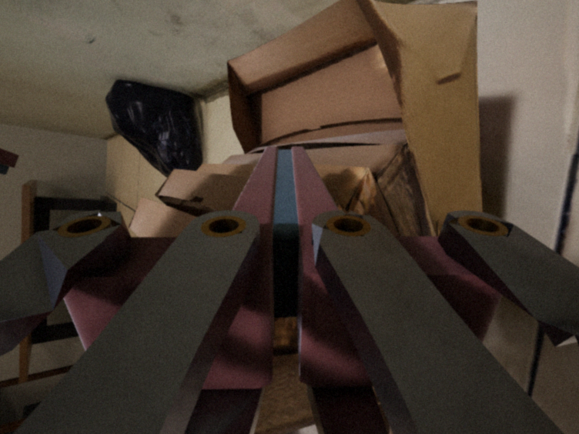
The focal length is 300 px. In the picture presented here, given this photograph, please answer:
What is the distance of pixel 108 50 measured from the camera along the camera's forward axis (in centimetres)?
43.0

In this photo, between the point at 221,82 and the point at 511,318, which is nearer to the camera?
the point at 511,318

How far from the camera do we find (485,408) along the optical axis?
19 mm

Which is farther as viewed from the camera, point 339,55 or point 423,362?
point 339,55

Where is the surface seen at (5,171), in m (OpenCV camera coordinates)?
(-0.092, -0.015, 0.097)

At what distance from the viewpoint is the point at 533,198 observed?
191mm

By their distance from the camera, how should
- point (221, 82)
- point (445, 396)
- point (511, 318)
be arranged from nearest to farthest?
point (445, 396), point (511, 318), point (221, 82)

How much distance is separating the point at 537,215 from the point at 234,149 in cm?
43.1

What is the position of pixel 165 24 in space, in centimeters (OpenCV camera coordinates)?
(-14.0, -21.7, 33.7)

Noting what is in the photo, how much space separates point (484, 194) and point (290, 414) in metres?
0.20

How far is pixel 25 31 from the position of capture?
1.304ft

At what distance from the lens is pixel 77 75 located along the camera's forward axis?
56.6 cm

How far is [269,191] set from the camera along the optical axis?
0.213 feet

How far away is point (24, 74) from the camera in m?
0.60

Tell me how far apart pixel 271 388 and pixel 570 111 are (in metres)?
0.23

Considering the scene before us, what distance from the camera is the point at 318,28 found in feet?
0.52

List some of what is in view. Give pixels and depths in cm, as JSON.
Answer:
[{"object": "black plastic bag", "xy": [140, 116], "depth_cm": 55.9}]

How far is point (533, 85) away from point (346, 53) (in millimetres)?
125
